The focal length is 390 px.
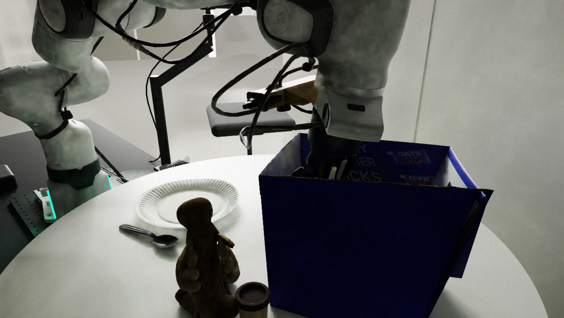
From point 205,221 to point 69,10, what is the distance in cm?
38.9

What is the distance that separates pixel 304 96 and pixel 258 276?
1.065 ft

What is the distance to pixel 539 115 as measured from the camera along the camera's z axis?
3.026 ft

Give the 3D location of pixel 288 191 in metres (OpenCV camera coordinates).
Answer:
(0.008, 0.043, 0.515)

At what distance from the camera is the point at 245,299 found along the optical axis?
21.64 inches

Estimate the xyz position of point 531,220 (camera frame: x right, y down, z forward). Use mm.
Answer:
(614, 151, 971)

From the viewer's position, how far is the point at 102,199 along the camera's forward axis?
91.1 cm

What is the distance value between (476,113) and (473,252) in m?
0.532

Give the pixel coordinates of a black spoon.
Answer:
[159,242]

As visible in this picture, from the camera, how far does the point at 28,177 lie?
1303mm

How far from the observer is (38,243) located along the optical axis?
0.756m

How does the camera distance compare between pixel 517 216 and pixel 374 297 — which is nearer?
pixel 374 297

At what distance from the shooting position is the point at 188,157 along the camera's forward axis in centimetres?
116.6

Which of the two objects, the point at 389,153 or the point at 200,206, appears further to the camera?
the point at 389,153

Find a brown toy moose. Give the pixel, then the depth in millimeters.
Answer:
[199,301], 541 millimeters

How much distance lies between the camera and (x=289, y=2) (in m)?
0.444

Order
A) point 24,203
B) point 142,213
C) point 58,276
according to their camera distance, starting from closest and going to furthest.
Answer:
point 58,276
point 142,213
point 24,203

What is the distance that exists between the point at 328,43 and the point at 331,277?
311 mm

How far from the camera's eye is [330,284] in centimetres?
55.2
